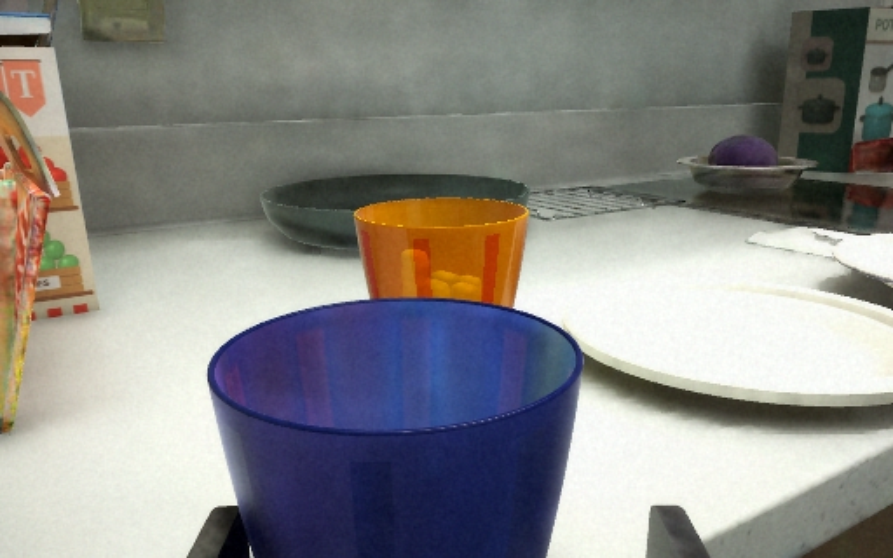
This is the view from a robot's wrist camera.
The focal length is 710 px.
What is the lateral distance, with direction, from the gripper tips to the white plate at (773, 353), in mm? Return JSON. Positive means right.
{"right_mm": 165}
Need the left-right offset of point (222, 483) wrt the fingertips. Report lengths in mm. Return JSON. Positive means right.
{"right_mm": -80}
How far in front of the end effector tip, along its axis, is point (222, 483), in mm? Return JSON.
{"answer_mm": 77}
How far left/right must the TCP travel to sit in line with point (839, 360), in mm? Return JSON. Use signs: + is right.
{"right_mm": 193}
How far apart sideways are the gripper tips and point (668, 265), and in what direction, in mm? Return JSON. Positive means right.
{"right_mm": 169}
